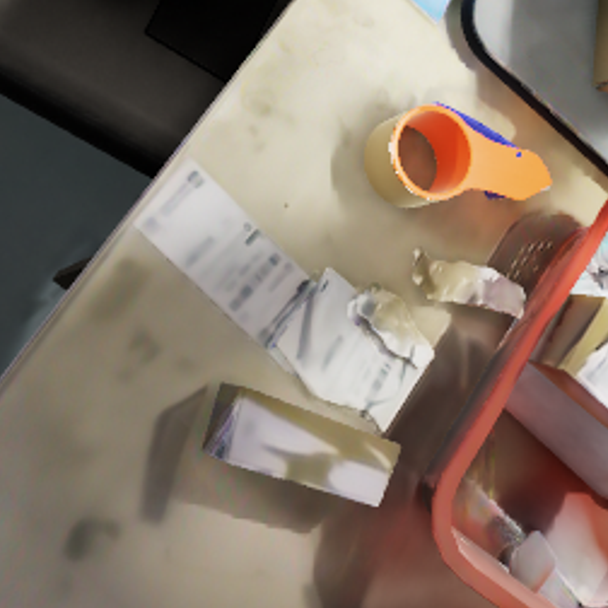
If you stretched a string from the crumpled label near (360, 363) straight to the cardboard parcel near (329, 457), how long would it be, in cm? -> Best guess: 10.5 cm.
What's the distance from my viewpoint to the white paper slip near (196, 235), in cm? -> The white paper slip near (196, 235) sits about 77.0 cm away.
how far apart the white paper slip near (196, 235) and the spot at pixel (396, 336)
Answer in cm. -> It comes to 19.3 cm.
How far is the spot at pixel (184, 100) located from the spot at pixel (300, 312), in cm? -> Looks like 64.4 cm.
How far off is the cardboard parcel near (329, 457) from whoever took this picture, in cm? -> That's 74.6 cm.
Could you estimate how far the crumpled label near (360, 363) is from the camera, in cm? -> Roughly 82.0 cm.
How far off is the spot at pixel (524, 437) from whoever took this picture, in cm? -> 88.0 cm, roughly.
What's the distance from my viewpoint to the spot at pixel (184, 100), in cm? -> About 133.7 cm.
